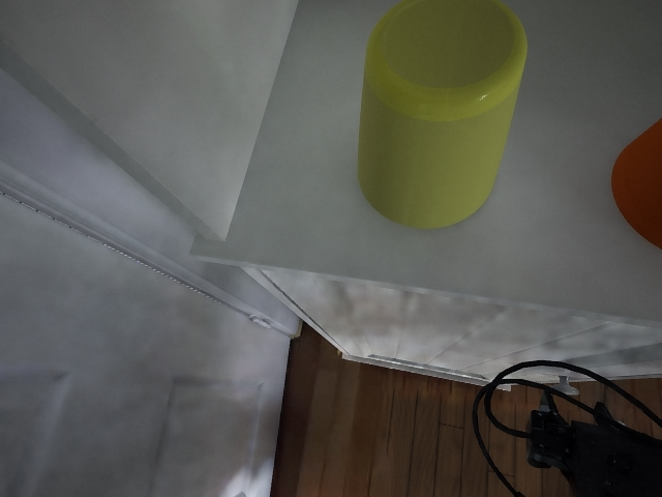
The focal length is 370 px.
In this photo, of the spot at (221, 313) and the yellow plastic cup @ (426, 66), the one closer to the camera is the yellow plastic cup @ (426, 66).
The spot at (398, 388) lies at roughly 94.0 cm from the camera.
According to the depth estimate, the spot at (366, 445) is 90.2 cm from the camera.
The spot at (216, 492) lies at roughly 63.0 cm from the camera.
